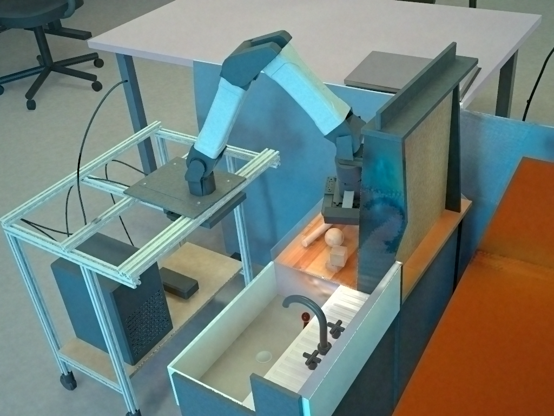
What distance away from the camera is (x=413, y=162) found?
1.224 metres

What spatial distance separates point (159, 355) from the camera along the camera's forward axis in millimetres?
1925

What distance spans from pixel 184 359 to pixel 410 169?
0.549 meters

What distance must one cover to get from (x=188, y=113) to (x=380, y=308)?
7.622ft

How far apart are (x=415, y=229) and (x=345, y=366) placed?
1.280 feet

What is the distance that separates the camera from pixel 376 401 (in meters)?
1.301

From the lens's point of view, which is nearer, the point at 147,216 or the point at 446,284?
the point at 446,284

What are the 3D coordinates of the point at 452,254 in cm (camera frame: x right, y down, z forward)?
(40.7, 10.9, 150.3)

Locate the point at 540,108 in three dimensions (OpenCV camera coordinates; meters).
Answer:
(1.217, -0.461, 2.991)

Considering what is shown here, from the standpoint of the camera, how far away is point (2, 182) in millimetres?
2863

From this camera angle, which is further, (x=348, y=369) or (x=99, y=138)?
(x=99, y=138)

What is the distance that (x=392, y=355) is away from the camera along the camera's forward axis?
1311 mm

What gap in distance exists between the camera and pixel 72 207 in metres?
2.642

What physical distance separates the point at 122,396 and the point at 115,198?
1059 mm

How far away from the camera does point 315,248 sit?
140.7 centimetres

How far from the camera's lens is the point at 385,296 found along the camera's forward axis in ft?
3.773

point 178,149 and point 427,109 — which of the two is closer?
point 427,109
